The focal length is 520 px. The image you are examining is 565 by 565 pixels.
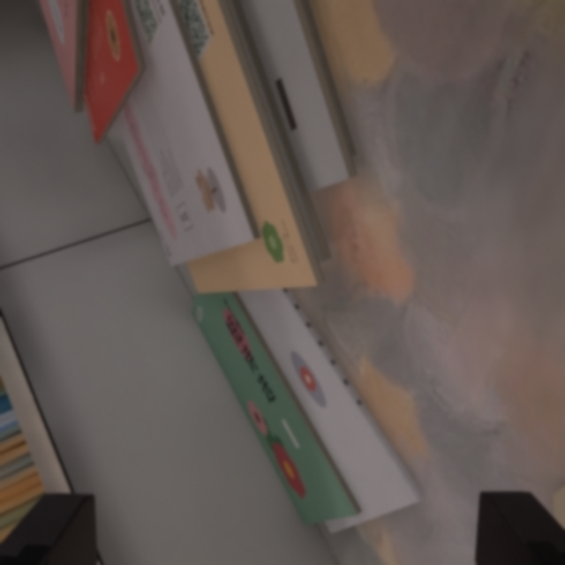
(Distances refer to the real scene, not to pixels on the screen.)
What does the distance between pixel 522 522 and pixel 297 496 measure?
0.39 meters

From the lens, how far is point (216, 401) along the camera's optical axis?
494mm

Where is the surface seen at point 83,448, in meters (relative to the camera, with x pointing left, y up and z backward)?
(0.173, -0.144, -0.448)

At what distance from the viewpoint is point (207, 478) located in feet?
1.51

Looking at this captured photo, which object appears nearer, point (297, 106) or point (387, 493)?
point (297, 106)

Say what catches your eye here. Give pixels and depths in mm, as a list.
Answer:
- red book (109, 58): 383 mm
- beige book (253, 147): 248 mm
- white book (292, 63): 223 mm
- pink book (58, 14): 470 mm
- green book (238, 356): 443 mm

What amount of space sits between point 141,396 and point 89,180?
25.4 centimetres

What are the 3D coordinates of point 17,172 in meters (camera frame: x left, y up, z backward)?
(0.287, 0.119, -0.557)

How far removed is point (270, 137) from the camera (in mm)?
235

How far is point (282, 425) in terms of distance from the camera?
0.41m

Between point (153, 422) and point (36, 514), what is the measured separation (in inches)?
15.91

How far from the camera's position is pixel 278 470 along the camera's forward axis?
46.7 centimetres

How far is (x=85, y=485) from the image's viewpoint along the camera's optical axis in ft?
1.43

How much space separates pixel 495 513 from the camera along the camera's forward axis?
0.286 feet

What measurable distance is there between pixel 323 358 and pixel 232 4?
197 mm

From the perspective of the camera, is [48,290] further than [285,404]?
Yes

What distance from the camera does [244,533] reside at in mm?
447

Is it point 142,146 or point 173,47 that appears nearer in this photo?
point 173,47
